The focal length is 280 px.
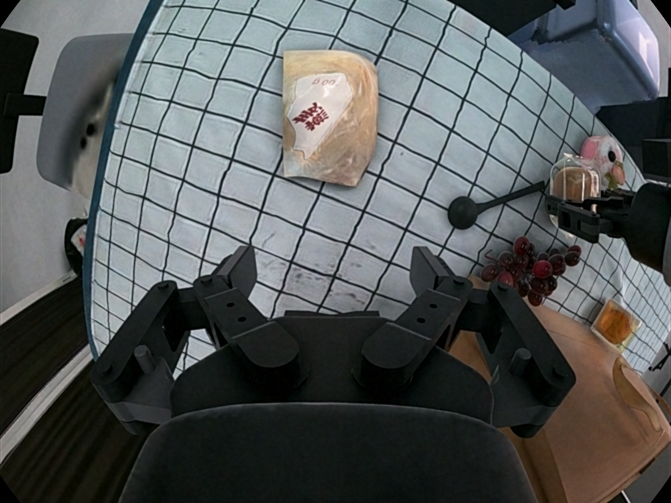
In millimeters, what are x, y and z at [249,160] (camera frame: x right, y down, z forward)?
(-84, -90, 255)

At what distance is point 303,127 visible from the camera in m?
0.219

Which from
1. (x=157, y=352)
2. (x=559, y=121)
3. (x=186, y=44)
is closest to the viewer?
(x=157, y=352)

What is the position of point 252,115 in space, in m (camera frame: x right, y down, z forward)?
(-0.081, -0.134, 0.241)

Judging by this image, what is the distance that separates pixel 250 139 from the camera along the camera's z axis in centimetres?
24.9

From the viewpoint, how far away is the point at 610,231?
0.530 ft

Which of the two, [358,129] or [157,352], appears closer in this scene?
[157,352]

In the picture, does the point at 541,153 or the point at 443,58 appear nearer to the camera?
the point at 443,58

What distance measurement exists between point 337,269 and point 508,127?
0.246 m

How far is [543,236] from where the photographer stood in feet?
0.902

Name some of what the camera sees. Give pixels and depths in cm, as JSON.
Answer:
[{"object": "clear plastic food container", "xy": [614, 329], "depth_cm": 26.3}, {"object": "black spoon", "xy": [466, 214], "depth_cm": 26.0}, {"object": "dark red grapes", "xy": [554, 262], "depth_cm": 24.6}]

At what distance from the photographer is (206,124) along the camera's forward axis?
242 millimetres

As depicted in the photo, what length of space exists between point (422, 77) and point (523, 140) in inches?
5.30

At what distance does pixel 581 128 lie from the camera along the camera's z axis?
232mm

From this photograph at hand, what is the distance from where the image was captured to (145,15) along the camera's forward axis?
0.628 ft

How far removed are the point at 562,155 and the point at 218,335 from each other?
1.263 ft

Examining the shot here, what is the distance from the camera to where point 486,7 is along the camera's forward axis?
0.886 ft

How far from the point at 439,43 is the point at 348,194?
189 mm
